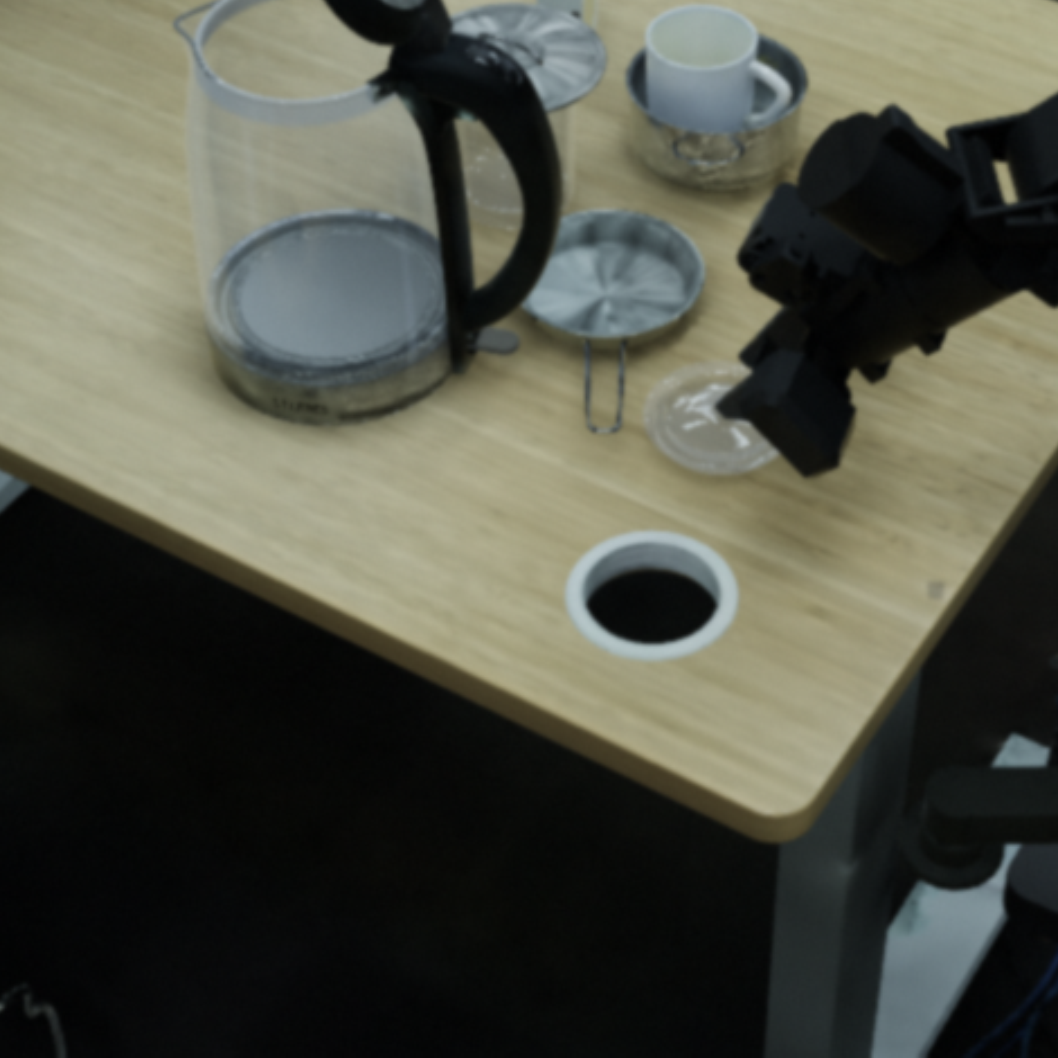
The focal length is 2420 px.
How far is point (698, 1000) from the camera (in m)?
2.071
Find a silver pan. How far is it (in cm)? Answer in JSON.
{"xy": [606, 273], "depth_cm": 153.0}
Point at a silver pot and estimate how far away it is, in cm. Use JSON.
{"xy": [725, 160], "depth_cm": 154.4}
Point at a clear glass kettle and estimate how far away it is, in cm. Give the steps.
Position in the image: (356, 296)
Endpoints: (185, 139), (540, 95)
Size in pixels = √((540 - 185)² + (139 - 95)²) = 358 px
Physical size ≈ 19.9 cm
Depth = focal length × physical size / size in pixels = 2420 × 19.9 / 358 = 134.5 cm
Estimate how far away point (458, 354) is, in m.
1.447
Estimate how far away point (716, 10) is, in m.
1.597
